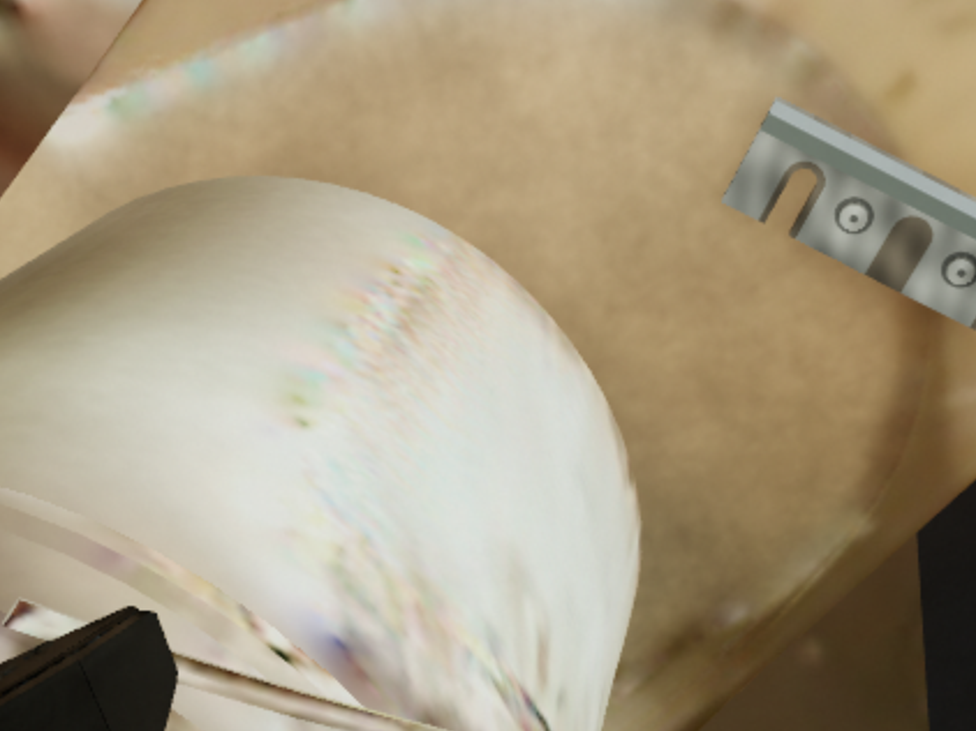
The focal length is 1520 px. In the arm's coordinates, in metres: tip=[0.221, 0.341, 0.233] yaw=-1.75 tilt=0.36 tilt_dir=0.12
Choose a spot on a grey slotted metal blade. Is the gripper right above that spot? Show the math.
Grey slotted metal blade: pixel (882, 211)
Spot straight below the gripper: (754, 66)
Gap right in the picture ≈ 0.031 m
Gap up in the picture ≈ -0.031 m
Picture right, in the arm's axes = (cos(yaw), sin(yaw)) = (cos(-1.75), sin(-1.75)) = (-0.178, -0.984)
Picture up, in the arm's axes = (-sin(yaw), cos(yaw)) = (0.984, -0.178)
Move = gap right × picture right + gap up × picture up = 0.031 × (-0.178, -0.984) + (-0.031) × (0.984, -0.178) = (-0.036, -0.025) m
New position = tip + move = (0.221, 0.341) + (-0.036, -0.025) = (0.185, 0.316) m
Length of the move = √((-0.036)² + (-0.025)²) = 0.044 m
Lined up (within 0.02 m)? 0.044 ≥ 0.02, so no
